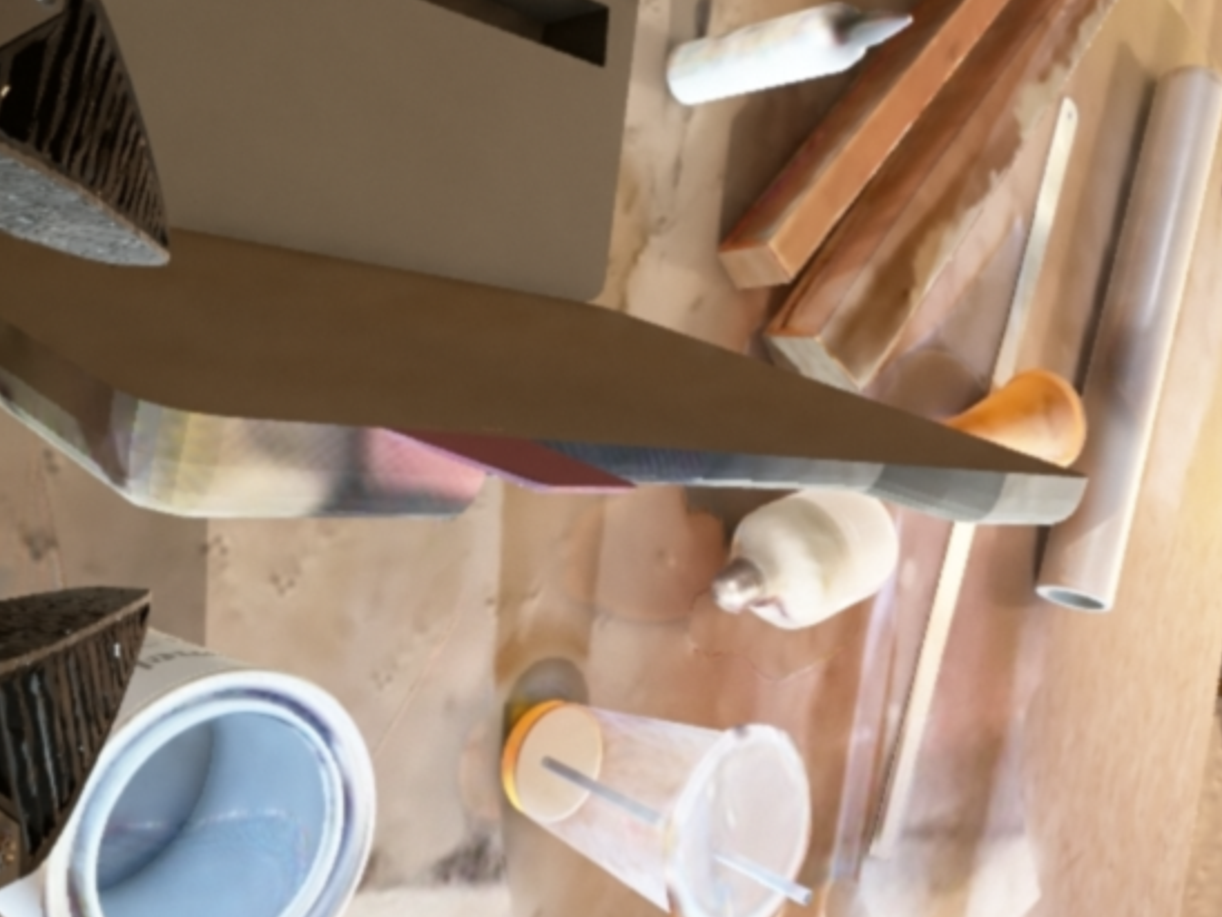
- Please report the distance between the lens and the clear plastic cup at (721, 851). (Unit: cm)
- 53.1 cm
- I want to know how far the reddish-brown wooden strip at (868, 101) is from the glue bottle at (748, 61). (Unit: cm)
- 15.9 cm
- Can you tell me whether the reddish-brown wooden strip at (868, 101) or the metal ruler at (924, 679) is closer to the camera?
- The reddish-brown wooden strip
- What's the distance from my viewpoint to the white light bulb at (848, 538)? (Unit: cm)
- 71.5 cm
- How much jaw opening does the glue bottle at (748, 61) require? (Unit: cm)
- 3.2 cm
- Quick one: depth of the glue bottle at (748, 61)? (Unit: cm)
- 64.1 cm
